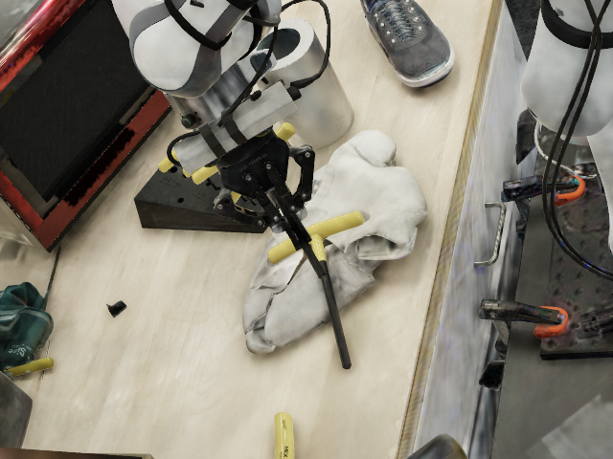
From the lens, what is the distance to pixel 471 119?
5.694 feet

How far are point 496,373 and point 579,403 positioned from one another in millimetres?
111

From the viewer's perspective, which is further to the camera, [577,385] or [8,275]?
[8,275]

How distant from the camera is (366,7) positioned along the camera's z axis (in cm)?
186.6

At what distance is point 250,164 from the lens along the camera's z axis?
1.445m

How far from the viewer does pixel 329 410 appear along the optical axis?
58.89 inches

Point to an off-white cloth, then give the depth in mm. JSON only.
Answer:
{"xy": [305, 297], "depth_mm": 1588}

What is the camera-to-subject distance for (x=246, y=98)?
1.431 m

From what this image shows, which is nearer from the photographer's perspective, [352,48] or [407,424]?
[407,424]

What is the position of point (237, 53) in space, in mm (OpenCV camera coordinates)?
(-68, -174, 1296)

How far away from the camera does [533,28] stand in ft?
10.182

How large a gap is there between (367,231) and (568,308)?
0.262 metres

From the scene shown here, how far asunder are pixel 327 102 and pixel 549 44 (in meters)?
0.524

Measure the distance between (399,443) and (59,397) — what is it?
0.482 metres

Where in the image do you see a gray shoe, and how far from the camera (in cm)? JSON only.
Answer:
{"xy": [398, 30], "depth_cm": 179.8}

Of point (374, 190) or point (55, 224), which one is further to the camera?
point (55, 224)

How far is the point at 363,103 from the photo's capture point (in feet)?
5.975

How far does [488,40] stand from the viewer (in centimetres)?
183.1

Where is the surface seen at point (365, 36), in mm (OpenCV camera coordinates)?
(86, -281, 1917)
